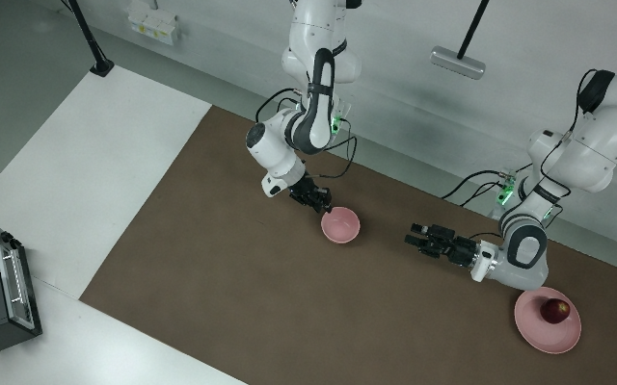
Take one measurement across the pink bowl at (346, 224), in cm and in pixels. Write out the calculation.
True span ≈ 11.8 cm
Edge pixels: (321, 225), (359, 225)
Span in the image = 359 − 321 = 38 px
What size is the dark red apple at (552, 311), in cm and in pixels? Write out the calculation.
True span ≈ 7.9 cm
Edge pixels: (544, 320), (563, 301)
Span in the image = √((563 − 544)² + (320 − 301)²) = 27 px
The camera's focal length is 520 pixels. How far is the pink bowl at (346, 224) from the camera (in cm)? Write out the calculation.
Distance = focal length × true span ÷ span in the image = 520 × 11.8 ÷ 38 = 161.5 cm
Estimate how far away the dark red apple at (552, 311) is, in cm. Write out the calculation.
Distance = focal length × true span ÷ span in the image = 520 × 7.9 ÷ 27 = 152.1 cm
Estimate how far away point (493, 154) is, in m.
2.389
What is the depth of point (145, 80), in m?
1.888
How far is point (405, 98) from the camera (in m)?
2.334
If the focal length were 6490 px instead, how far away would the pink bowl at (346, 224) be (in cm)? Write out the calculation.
Distance = focal length × true span ÷ span in the image = 6490 × 11.8 ÷ 38 = 2015.3 cm
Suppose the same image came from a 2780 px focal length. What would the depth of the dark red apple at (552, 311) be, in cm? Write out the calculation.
Distance = focal length × true span ÷ span in the image = 2780 × 7.9 ÷ 27 = 813.4 cm
